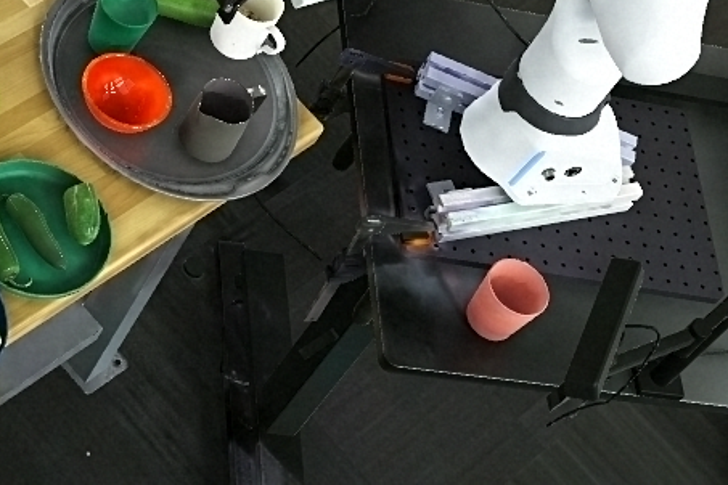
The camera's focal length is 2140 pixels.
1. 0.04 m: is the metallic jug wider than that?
yes
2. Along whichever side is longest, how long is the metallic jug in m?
0.11
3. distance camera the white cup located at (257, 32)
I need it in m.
2.63
